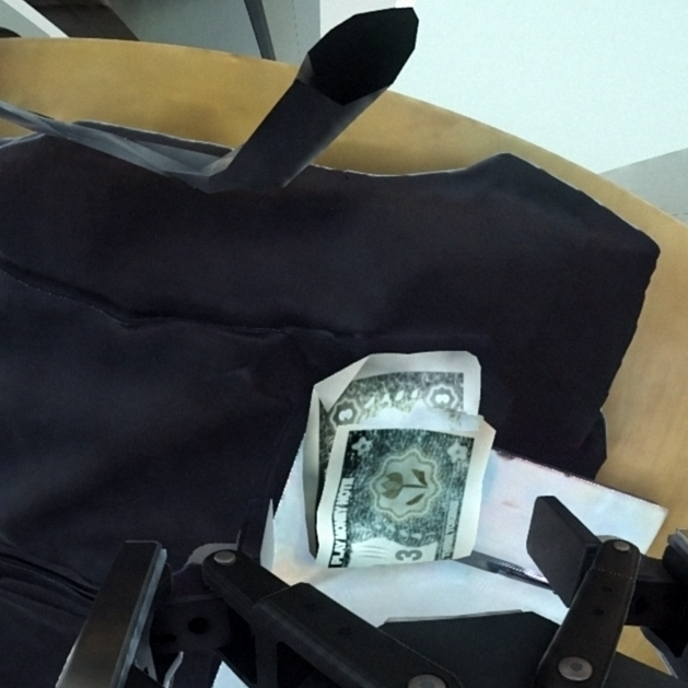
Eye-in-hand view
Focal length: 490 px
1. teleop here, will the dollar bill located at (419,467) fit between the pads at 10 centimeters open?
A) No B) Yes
B) Yes
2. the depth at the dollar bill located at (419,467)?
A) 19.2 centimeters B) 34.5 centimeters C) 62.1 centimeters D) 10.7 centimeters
A) 19.2 centimeters
